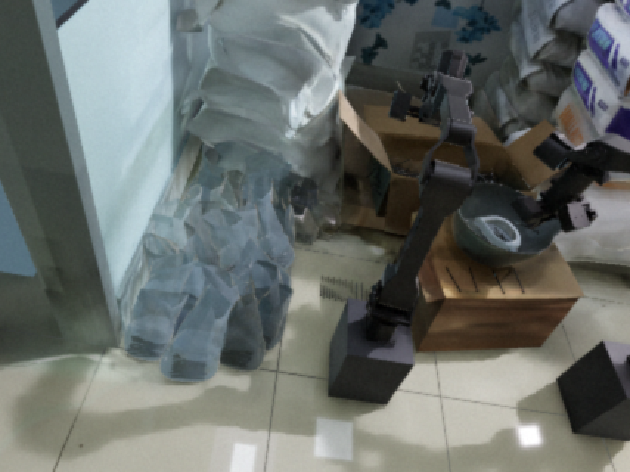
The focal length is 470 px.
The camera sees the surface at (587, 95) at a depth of 128.8 centimetres.
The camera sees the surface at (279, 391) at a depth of 106.8 centimetres.
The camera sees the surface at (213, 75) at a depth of 122.1 centimetres.
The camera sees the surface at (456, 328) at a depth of 117.0 centimetres.
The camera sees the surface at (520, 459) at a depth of 106.6 centimetres.
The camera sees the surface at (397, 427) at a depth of 106.4 centimetres.
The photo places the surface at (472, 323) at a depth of 116.9 centimetres.
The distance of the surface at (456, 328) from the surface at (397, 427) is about 28.3 centimetres.
